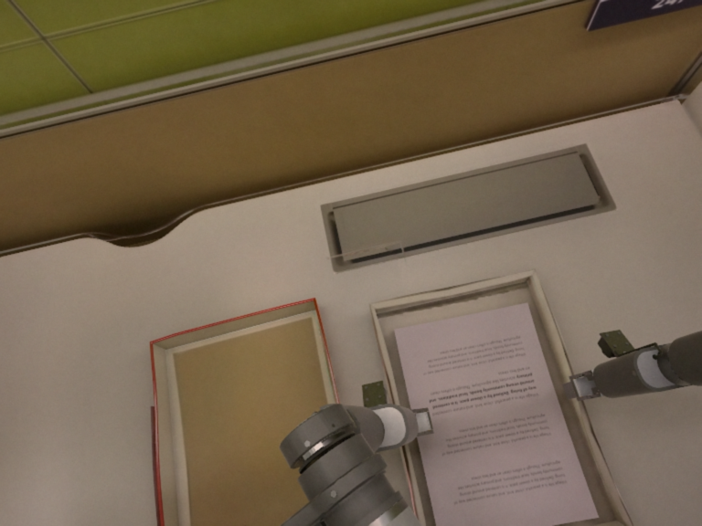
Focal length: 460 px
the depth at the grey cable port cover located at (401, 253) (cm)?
79.5
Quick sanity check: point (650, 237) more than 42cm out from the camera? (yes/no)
Yes.
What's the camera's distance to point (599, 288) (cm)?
73.9
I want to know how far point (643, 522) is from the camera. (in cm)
62.0
